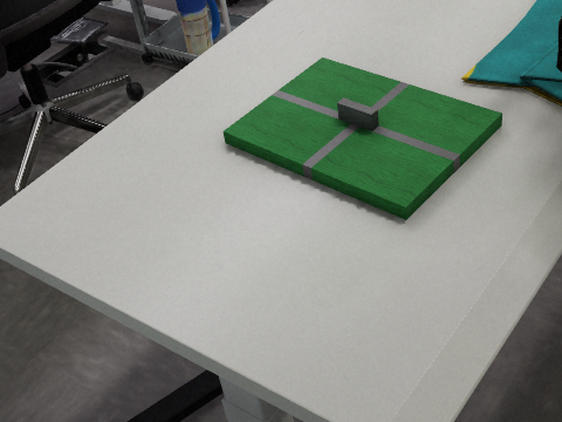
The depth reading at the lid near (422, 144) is 102.8 cm.
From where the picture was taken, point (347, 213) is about 98.0 cm away.
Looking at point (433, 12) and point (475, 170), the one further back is point (433, 12).
